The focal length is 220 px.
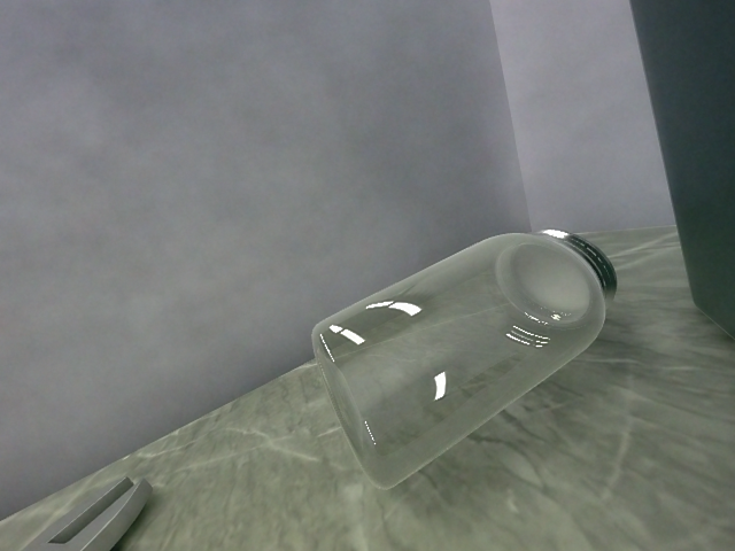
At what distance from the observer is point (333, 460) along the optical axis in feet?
0.346

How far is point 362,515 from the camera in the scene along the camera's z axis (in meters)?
0.081

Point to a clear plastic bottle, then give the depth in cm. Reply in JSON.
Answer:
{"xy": [423, 338], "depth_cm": 7.4}

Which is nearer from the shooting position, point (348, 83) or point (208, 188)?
point (208, 188)

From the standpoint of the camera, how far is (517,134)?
0.305m

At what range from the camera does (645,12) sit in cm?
8.6

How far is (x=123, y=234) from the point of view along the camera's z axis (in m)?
0.186

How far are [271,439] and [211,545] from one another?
0.149ft

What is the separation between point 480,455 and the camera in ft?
0.283

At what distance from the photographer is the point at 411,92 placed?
0.841ft

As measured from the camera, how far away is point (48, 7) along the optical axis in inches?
6.38

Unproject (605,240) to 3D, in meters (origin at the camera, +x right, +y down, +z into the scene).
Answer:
(0.250, -0.037, 0.230)

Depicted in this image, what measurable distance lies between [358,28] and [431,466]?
1.217 ft

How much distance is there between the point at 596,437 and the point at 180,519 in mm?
184

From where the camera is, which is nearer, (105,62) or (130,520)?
(130,520)

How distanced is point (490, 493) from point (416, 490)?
2.6 cm

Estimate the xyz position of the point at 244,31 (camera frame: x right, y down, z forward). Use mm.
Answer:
(-114, -225, 201)

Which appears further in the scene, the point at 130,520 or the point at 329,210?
the point at 329,210
